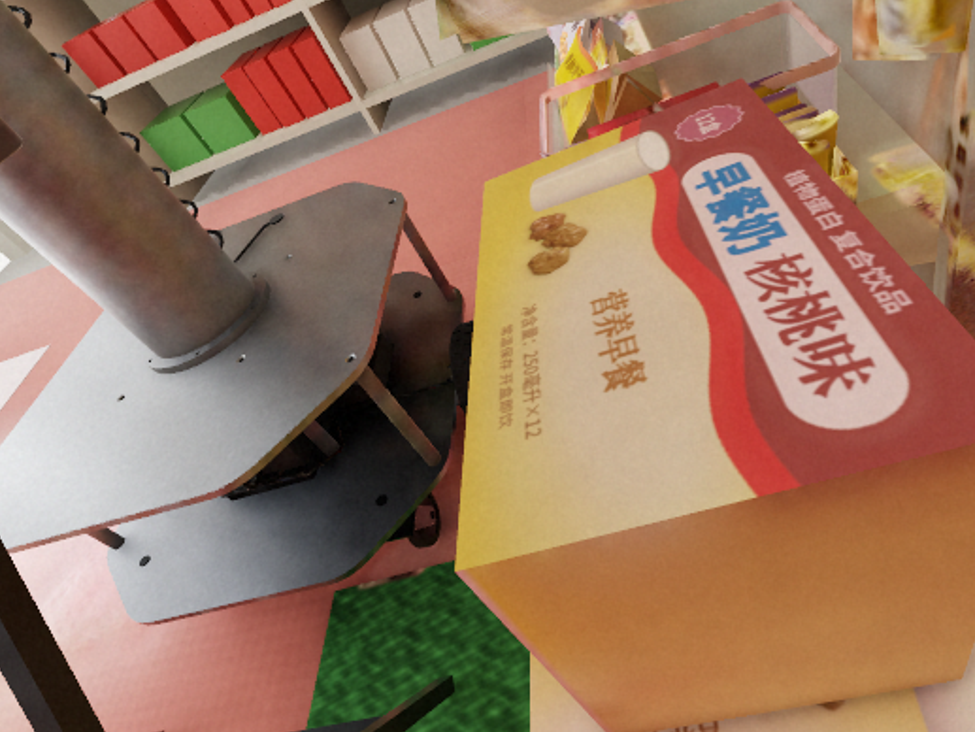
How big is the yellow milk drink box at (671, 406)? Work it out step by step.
Actual size ≈ 33.1 cm
Opposite edges: (482, 194), (919, 686)
Apparent size = √((919 - 482)² + (686 - 194)²) = 658 px
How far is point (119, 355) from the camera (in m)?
0.890
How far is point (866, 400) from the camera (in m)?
0.181
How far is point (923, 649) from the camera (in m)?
0.256
